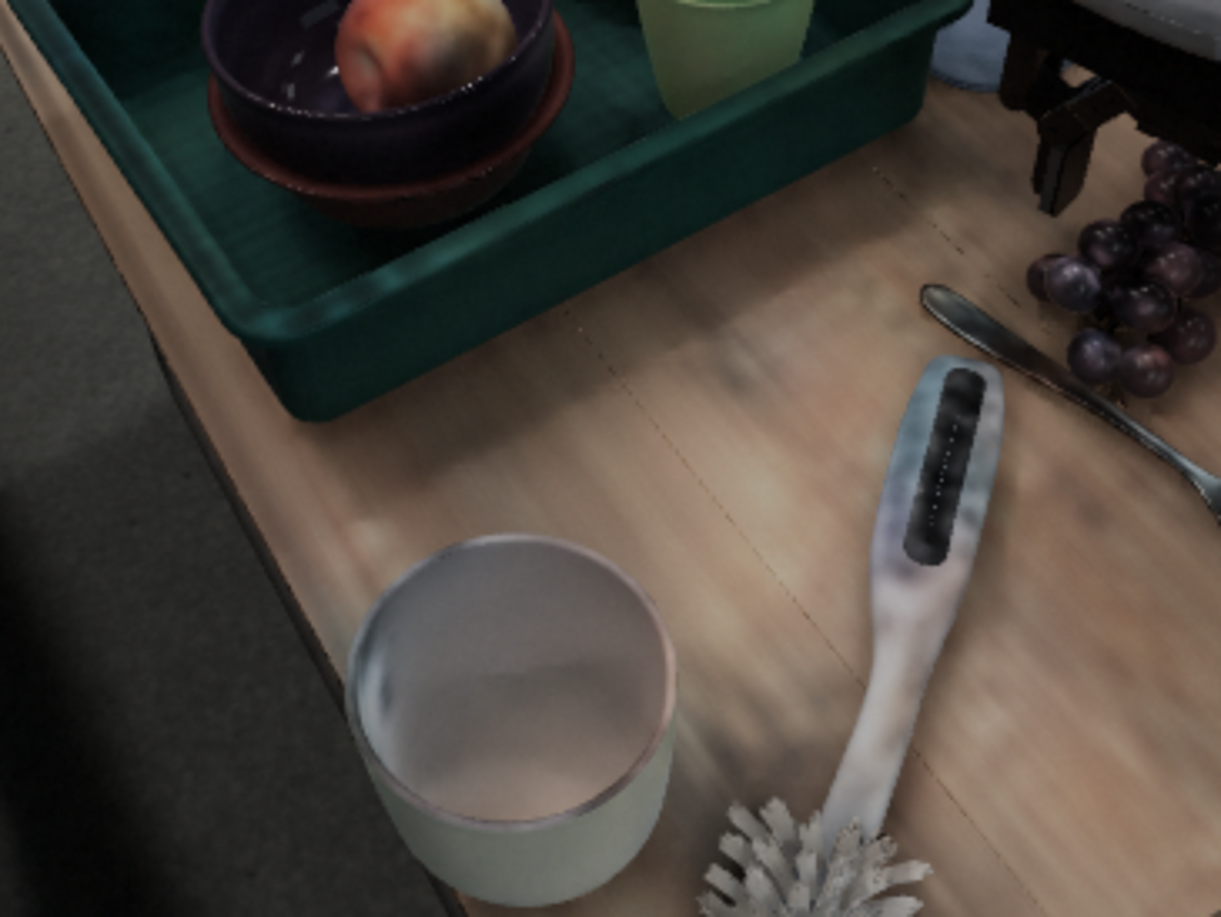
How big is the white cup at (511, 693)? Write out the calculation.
Physical size ≈ 10.7 cm
Opposite edges: (511, 532), (511, 906)
Size in pixels = 906 − 532 = 374 px
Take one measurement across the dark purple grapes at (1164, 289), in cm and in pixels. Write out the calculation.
Physical size ≈ 6.1 cm
Opposite edges: (1095, 221), (1217, 342)
Size in pixels = √((1217 − 1095)² + (342 − 221)²) = 172 px
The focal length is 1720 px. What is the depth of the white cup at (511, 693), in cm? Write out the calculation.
Depth = focal length × physical size ÷ size in pixels = 1720 × 10.7 ÷ 374 = 49.2 cm
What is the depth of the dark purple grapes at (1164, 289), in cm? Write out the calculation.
Depth = focal length × physical size ÷ size in pixels = 1720 × 6.1 ÷ 172 = 61.0 cm
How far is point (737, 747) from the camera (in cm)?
55.1
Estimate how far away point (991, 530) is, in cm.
59.9
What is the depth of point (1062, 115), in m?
0.639
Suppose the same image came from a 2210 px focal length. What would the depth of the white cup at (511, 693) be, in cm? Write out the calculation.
Depth = focal length × physical size ÷ size in pixels = 2210 × 10.7 ÷ 374 = 63.2 cm
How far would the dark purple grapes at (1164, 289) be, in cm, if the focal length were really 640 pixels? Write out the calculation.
Depth = focal length × physical size ÷ size in pixels = 640 × 6.1 ÷ 172 = 22.7 cm
